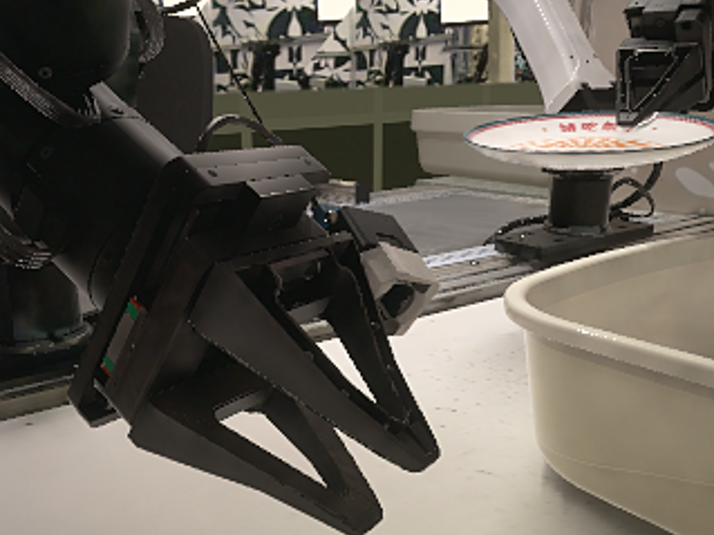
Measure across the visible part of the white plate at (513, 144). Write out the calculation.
Real size ≈ 16.1 cm
Opposite edges: (463, 141), (713, 141)
Size in the image = 713 − 463 = 250 px
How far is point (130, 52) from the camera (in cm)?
31.0
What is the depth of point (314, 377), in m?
0.216
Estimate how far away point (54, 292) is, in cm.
52.8
